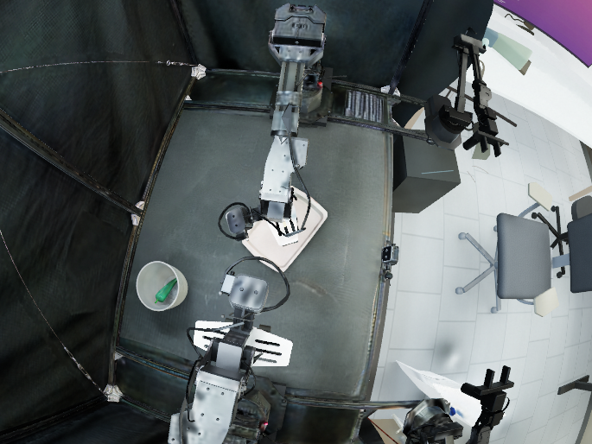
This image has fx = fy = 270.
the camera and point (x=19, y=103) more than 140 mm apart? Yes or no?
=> Yes
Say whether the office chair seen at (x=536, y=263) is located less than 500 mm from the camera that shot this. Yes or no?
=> No
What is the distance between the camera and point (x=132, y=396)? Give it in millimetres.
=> 584 mm
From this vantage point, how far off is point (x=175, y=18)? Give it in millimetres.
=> 618 mm
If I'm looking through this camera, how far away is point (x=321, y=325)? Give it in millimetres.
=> 668 mm
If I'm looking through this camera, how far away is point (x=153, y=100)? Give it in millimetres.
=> 693 mm
